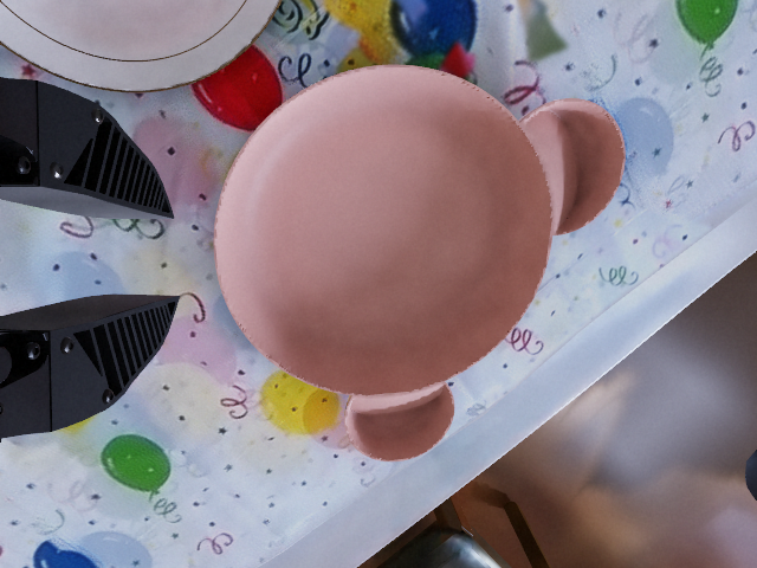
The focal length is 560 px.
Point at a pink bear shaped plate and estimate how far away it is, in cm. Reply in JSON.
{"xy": [390, 236], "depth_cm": 31.3}
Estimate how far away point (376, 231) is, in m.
0.31
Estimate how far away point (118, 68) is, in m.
0.25
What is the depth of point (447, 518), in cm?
91.9
